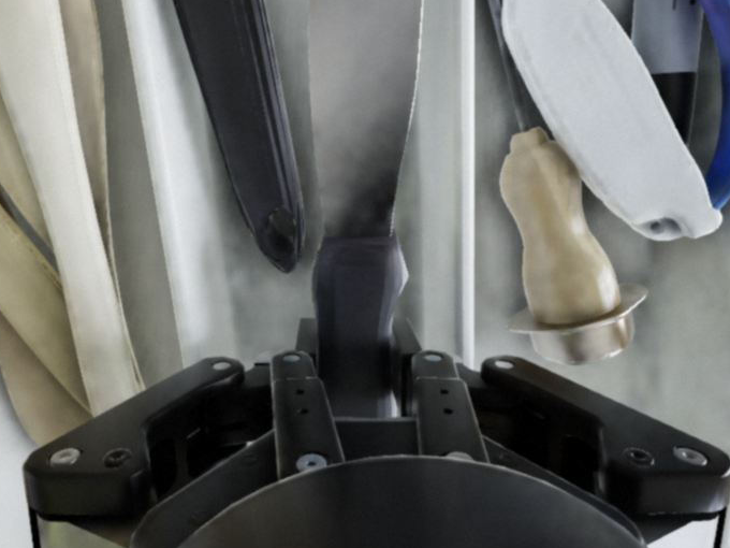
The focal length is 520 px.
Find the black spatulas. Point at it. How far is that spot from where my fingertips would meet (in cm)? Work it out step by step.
Where the fingertips would meet: at (353, 344), depth ~ 19.2 cm
Black spatulas: at (224, 23), depth ~ 14.9 cm
Ahead = object depth - fingertip depth = 14.9 - 19.2 = -4.3 cm
Right of the fingertips ~ -3.9 cm
Down from the fingertips ~ -10.0 cm
Distance = sqrt(ahead**2 + right**2 + down**2) = sqrt((-4.3)**2 + (-3.9)**2 + (-10.0)**2) = 11.6 cm
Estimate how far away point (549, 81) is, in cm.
16.4
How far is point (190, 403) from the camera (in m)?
0.124
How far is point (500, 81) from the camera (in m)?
0.192
